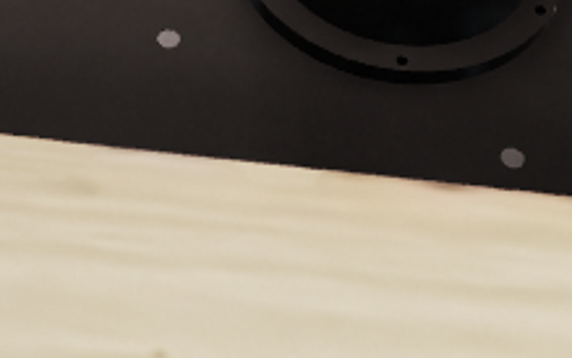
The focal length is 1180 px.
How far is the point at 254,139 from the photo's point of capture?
2.035 feet

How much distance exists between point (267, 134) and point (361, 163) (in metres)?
0.051

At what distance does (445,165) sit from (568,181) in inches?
2.50

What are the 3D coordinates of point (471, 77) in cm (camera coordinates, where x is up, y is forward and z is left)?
(5.6, 65.7, -10.1)

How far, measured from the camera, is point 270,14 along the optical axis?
65.4cm

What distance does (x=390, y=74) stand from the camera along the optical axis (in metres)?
0.644

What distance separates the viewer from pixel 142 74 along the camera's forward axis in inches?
24.98

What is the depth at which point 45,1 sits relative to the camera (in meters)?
0.654

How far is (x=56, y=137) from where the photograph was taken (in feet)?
1.992

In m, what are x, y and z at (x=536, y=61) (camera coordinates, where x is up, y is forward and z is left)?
(0.065, 0.668, -0.138)

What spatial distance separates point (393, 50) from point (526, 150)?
88mm

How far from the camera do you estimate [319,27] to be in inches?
25.57

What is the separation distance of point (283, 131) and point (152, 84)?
7.5 centimetres

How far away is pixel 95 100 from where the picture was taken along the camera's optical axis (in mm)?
622

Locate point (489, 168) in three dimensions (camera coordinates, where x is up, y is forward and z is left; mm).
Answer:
(6, 627, -105)

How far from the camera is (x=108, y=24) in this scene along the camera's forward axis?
65.0 cm
